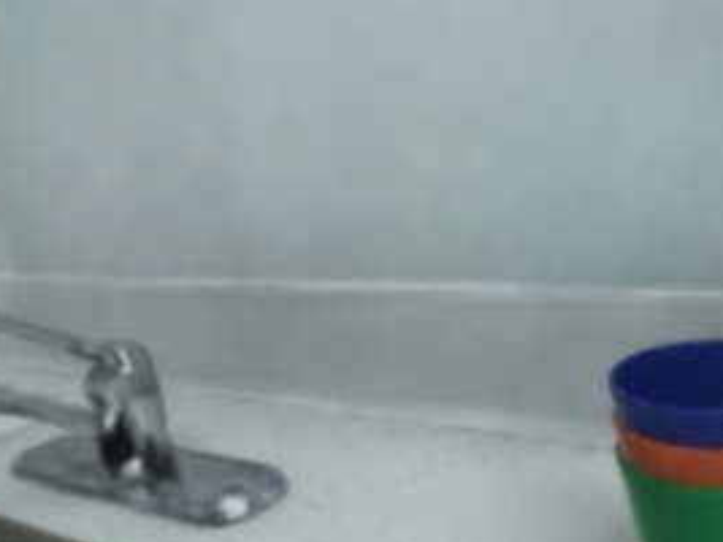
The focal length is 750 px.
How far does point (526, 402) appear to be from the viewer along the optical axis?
518 millimetres

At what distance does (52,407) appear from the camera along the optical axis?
0.524m

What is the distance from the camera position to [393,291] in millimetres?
577

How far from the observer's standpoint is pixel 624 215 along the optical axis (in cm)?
45.6

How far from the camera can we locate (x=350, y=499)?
0.481m

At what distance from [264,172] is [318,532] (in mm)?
323

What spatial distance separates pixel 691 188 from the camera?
1.384ft

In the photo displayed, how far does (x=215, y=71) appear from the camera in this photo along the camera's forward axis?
2.237ft

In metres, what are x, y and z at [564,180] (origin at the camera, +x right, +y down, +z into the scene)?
(0.136, -0.060, 0.479)

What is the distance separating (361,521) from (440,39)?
31.6 cm

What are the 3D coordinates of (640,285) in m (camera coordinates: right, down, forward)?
(0.179, 0.010, 0.456)

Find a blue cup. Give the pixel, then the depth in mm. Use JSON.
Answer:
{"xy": [694, 378], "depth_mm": 305}

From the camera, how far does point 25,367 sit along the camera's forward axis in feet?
3.124
